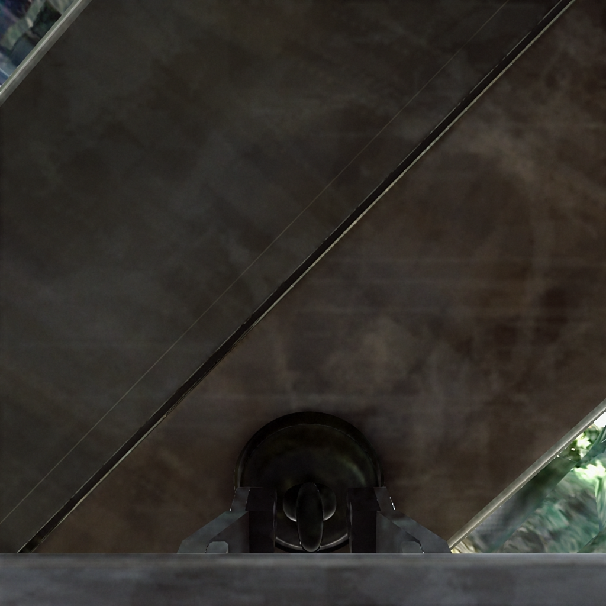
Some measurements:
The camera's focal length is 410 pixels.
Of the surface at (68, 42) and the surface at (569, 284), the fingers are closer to the surface at (569, 284).
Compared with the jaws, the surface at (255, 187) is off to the left.
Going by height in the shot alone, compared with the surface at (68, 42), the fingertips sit lower.
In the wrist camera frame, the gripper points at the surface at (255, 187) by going up.
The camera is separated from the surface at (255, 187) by 16 cm.
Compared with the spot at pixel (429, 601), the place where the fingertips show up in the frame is higher.
